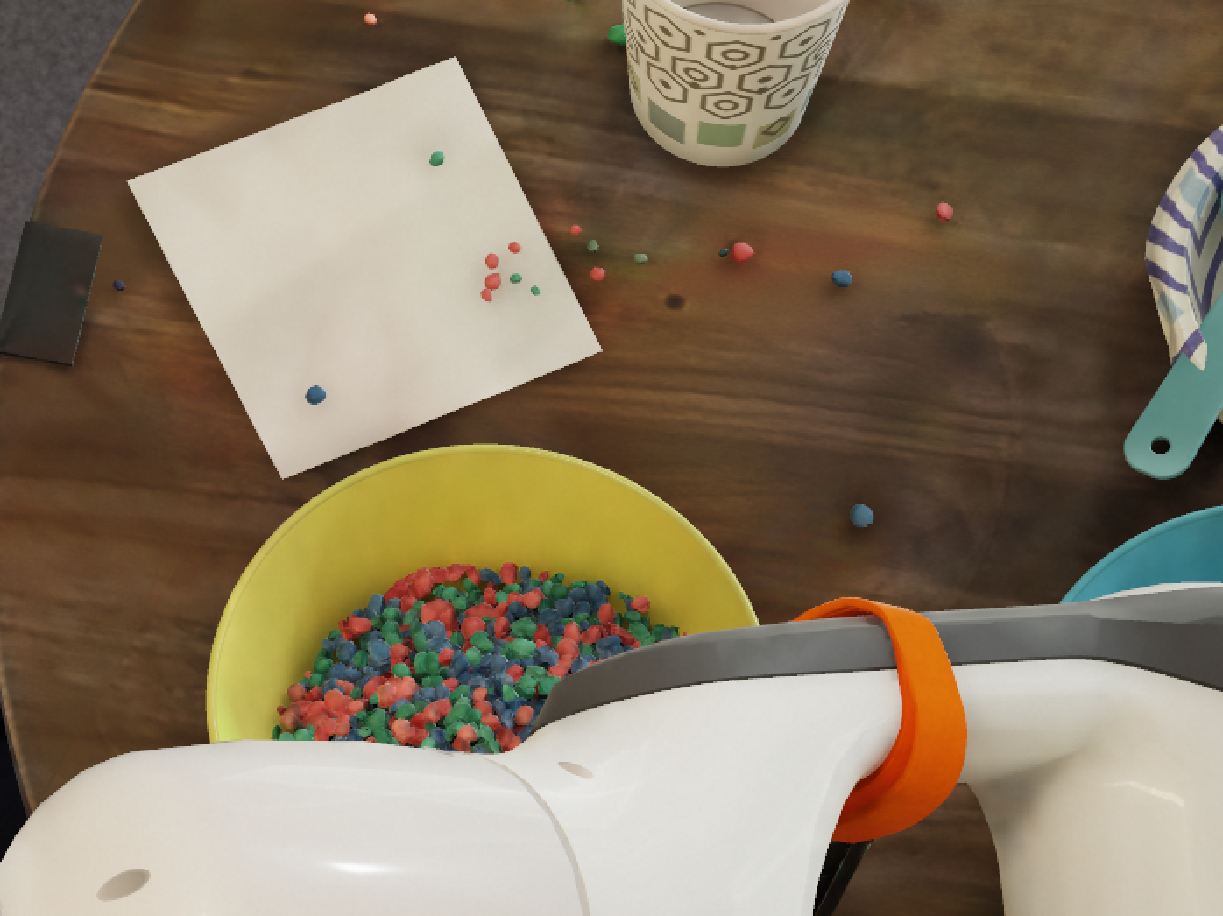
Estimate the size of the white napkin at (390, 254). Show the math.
True span ≈ 11.9 cm
Endpoints: (205, 331), (526, 199)
Span in the image = √((526 - 205)² + (331 - 199)²) = 347 px
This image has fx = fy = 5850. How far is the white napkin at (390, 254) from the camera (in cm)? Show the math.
Depth = focal length · true span / span in the image = 5850 · 11.9 / 347 = 200.6 cm
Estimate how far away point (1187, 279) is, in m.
1.919
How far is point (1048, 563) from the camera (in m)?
1.913
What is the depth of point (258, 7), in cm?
200.6
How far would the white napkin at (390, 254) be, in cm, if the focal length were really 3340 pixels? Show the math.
Depth = focal length · true span / span in the image = 3340 · 11.9 / 347 = 114.5 cm
